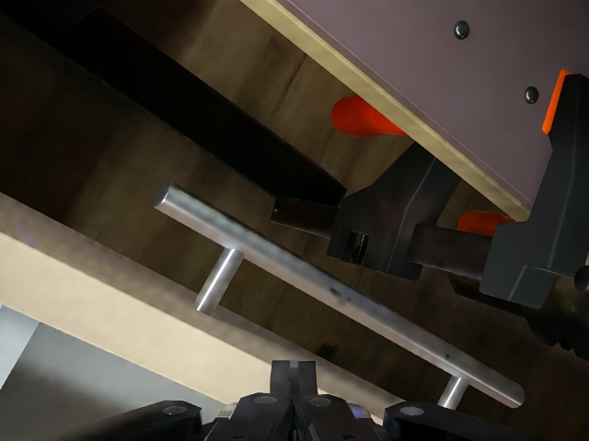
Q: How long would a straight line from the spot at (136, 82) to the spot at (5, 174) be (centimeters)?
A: 23.3 cm
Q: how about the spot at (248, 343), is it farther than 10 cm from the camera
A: yes
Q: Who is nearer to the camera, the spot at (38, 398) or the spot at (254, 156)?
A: the spot at (38, 398)
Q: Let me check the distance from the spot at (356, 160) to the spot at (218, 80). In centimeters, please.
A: 27.2 cm
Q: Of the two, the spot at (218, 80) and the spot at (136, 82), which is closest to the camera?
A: the spot at (136, 82)
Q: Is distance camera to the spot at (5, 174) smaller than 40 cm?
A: no
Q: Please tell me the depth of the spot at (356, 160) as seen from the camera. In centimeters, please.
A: 118.5 cm
